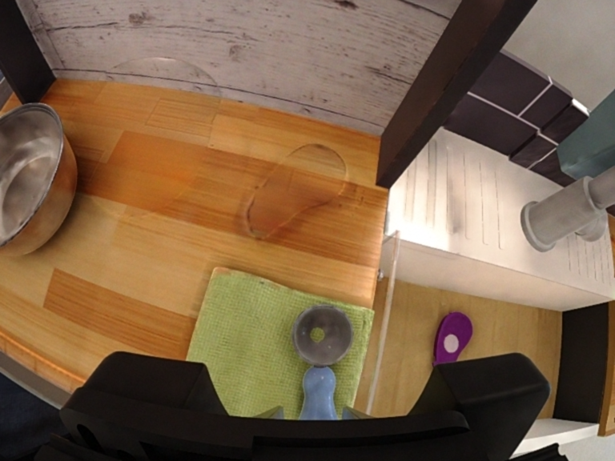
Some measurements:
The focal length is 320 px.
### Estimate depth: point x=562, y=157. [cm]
21 cm

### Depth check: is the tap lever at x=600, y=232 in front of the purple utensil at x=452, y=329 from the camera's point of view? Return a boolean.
True

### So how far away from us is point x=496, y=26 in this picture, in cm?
9 cm

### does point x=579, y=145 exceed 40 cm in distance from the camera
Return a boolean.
False

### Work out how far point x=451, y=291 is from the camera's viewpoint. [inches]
13 in

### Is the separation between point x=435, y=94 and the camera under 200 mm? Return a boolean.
True

